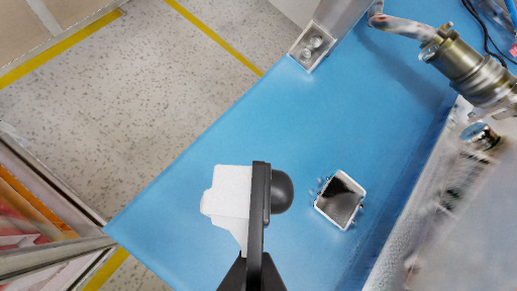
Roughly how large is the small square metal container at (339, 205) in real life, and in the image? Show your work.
Physical size: about 4.4 cm
Edge pixels: (323, 186), (356, 213)
Size in pixels = sqrt((356 - 323)^2 + (213 - 186)^2) = 43 px
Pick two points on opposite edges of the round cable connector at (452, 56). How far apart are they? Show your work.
Physical size: about 12.9 cm
Edge pixels: (403, 18), (503, 95)
Size in pixels = sqrt((503 - 403)^2 + (95 - 18)^2) = 126 px
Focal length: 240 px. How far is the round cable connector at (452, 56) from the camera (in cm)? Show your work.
Distance from the camera = focal length * physical size / size in pixels = 240 * 12.9 / 126 = 24.6 cm
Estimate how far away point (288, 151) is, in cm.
25.7
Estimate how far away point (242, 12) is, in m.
1.447
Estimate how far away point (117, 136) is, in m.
1.076
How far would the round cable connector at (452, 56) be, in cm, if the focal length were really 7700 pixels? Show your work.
Distance from the camera = focal length * physical size / size in pixels = 7700 * 12.9 / 126 = 788.3 cm
